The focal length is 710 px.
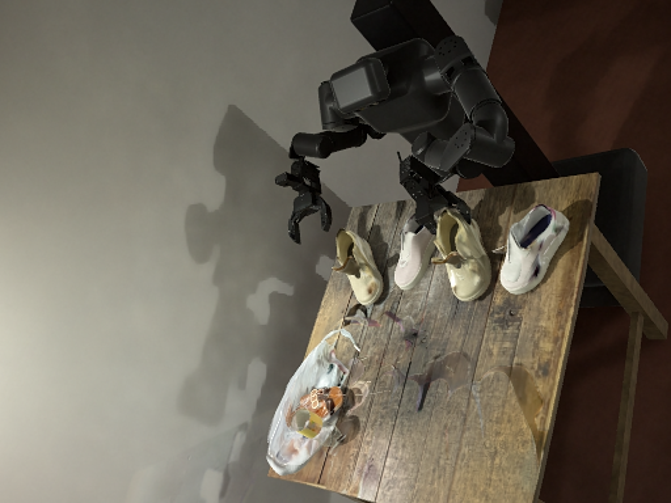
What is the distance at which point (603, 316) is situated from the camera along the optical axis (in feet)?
8.679

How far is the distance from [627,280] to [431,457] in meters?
0.900

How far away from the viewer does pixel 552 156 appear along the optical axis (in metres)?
3.188

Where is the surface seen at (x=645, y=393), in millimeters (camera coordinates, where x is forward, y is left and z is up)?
(2408, -1057, -485)

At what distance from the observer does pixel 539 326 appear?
5.823 ft

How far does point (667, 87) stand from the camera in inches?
117.49

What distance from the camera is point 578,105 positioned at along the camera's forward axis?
10.639 ft

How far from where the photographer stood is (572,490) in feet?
7.871

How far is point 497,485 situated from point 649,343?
1141 millimetres

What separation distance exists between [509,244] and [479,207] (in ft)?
0.922

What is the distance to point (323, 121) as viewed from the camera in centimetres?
210.1

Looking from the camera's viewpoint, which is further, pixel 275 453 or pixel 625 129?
pixel 625 129

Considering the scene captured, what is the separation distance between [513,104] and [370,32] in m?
1.728

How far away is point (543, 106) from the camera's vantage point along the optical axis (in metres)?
3.378

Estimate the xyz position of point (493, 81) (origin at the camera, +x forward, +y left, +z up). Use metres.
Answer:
(3.690, -0.825, 0.887)

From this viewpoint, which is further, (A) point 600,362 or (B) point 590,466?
(A) point 600,362

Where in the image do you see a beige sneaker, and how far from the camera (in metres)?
(358, 266), 2.168 metres

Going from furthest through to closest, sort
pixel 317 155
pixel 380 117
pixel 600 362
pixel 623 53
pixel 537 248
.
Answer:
pixel 623 53 → pixel 600 362 → pixel 317 155 → pixel 380 117 → pixel 537 248

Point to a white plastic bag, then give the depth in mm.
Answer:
[295,453], 1992 mm
